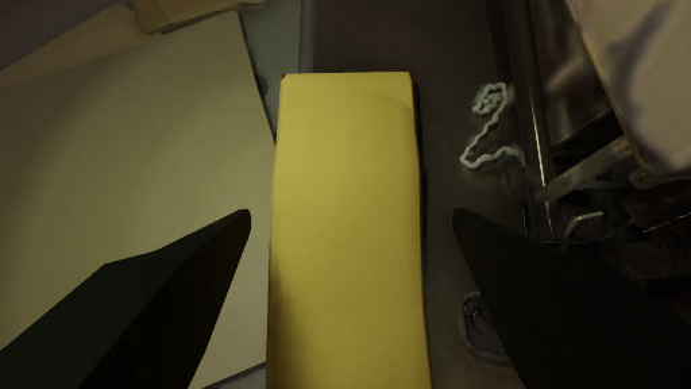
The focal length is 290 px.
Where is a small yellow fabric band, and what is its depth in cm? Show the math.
Location: (366, 201)
Endpoints: (269, 230), (422, 230)
Size in pixels = 422 - 269 = 153 px
Actual size ~ 4.5 cm
Depth = focal length * actual size / size in pixels = 290 * 4.5 / 153 = 8.5 cm
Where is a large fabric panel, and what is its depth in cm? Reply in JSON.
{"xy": [116, 22], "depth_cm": 22.4}
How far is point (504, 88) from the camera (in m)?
0.10
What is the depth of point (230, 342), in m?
0.16
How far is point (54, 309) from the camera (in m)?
0.04
